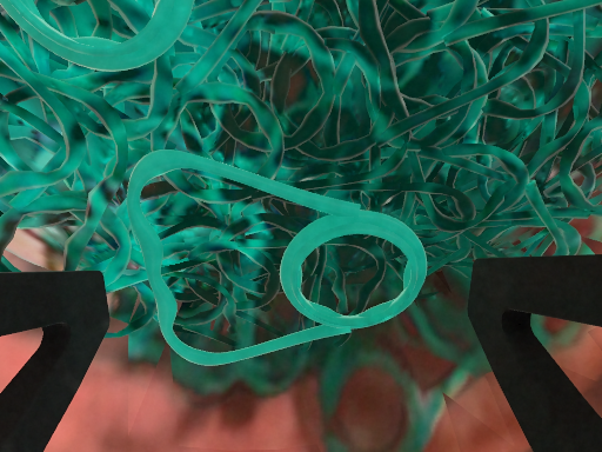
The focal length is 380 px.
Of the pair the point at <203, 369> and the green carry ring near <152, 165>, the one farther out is the point at <203, 369>.
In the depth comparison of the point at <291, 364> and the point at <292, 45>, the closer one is the point at <292, 45>.
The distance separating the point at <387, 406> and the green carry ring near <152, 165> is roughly 11.7 cm.
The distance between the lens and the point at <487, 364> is 14.6 cm.
